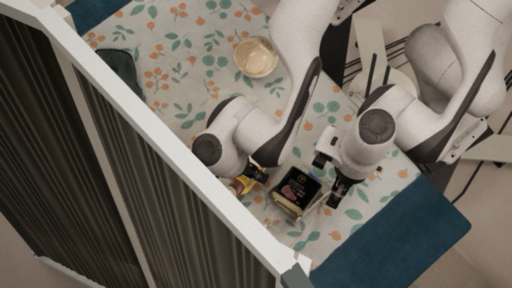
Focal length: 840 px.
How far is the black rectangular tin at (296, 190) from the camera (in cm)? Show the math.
Actual size ≈ 10.1 cm
Opposite edges: (284, 207), (308, 175)
Apparent size = √((308 - 284)² + (207 - 175)²) = 40 px
Depth = focal length · actual size / apparent size = 840 · 10.1 / 40 = 212.1 cm
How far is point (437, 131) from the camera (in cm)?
160.1
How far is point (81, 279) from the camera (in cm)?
270.1
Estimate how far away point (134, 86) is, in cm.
222.1
